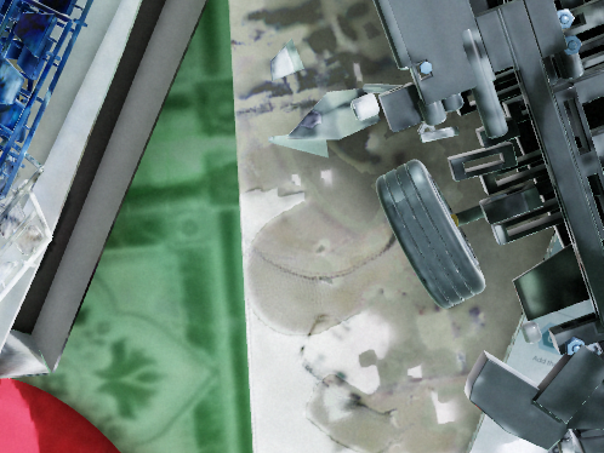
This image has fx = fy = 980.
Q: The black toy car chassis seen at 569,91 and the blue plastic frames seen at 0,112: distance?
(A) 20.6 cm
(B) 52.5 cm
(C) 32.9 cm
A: C
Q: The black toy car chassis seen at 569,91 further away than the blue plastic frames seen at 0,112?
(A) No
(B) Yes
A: A
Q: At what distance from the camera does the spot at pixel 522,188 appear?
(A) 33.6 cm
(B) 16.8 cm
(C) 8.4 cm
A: A
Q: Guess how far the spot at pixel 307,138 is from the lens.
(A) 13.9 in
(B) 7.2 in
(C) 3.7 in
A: A
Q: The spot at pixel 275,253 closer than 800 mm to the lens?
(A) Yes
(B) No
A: A
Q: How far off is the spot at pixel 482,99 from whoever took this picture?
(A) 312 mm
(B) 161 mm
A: A
